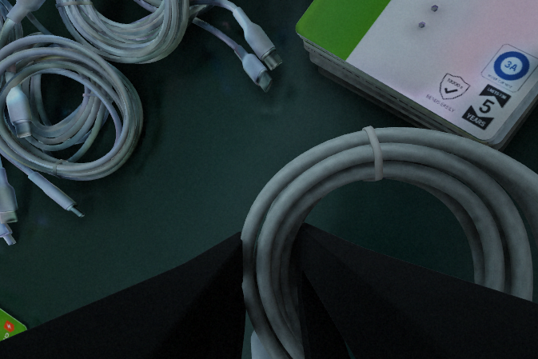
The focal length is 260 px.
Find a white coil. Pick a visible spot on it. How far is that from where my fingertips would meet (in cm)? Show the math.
Where the fingertips would meet: pixel (271, 246), depth ~ 7.8 cm
White coil: pixel (25, 160), depth ~ 15.1 cm
Forward = object depth - fingertip depth = 15.1 - 7.8 = 7.3 cm
Right of the fingertips ~ -14.2 cm
Down from the fingertips ~ -3.5 cm
Straight-line distance = sqrt(forward**2 + right**2 + down**2) = sqrt(7.3**2 + (-14.2)**2 + (-3.5)**2) = 16.3 cm
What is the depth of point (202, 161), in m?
0.16
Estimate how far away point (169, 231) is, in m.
0.16
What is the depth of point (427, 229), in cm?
12.8
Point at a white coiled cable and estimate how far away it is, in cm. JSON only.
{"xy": [504, 239], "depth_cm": 6.5}
